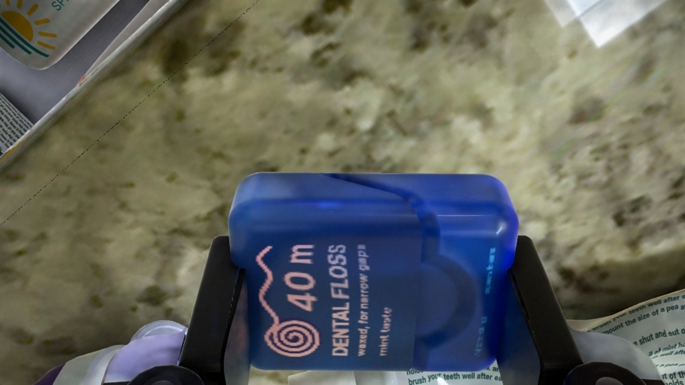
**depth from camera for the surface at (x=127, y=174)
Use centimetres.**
around 18.6 centimetres

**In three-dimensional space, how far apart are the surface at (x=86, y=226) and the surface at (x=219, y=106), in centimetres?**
around 5.5 centimetres

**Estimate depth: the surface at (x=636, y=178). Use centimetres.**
around 18.6 centimetres

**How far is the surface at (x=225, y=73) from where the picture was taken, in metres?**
around 0.172 metres

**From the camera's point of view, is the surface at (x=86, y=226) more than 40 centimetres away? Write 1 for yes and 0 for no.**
0

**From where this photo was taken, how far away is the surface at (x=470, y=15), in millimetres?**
around 165 millimetres

